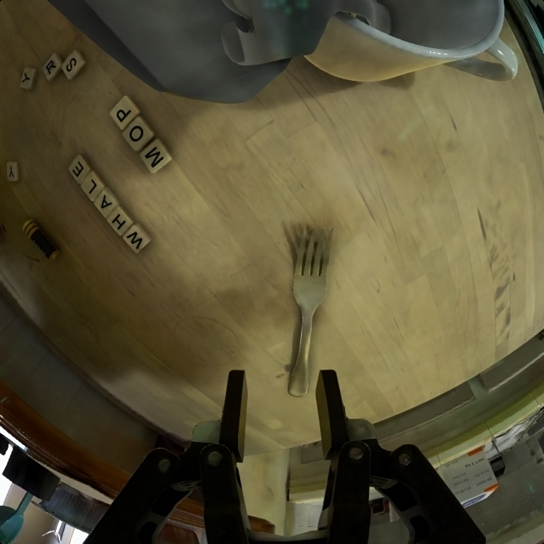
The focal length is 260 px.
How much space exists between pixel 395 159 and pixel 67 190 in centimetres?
26.3

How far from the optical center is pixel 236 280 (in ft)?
0.694

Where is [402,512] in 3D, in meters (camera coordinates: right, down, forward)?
(0.052, 0.095, 0.064)

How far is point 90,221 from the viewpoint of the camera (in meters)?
0.189

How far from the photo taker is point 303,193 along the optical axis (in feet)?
0.572

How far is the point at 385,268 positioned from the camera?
200 mm

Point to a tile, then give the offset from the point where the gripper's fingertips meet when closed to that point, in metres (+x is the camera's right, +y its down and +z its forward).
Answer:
(104, 201), offset (-0.137, -0.108, 0.053)

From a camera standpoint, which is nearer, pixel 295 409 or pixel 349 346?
pixel 349 346

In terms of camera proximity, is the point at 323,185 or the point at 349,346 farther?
the point at 349,346

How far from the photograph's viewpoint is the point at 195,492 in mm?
283

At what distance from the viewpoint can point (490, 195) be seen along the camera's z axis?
6.32 inches

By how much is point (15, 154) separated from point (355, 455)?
0.341 metres

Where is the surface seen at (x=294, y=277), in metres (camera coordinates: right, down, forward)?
(0.018, 0.004, 0.208)

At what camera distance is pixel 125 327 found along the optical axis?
24.8 cm

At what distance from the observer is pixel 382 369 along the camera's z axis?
10.34 inches

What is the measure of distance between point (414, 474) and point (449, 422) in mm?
707

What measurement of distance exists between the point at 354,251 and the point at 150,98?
18.7 cm

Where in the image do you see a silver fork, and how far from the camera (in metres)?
[311,295], 0.211 metres

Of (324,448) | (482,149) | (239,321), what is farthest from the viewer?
(239,321)
